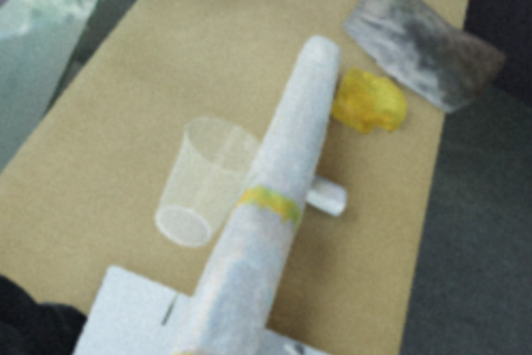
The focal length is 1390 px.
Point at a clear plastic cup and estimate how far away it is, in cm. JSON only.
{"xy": [189, 193], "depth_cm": 144.0}
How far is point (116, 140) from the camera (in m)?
1.58
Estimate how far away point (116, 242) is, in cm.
142.5
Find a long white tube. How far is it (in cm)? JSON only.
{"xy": [233, 283], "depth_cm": 133.1}
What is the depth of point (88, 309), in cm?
132.3
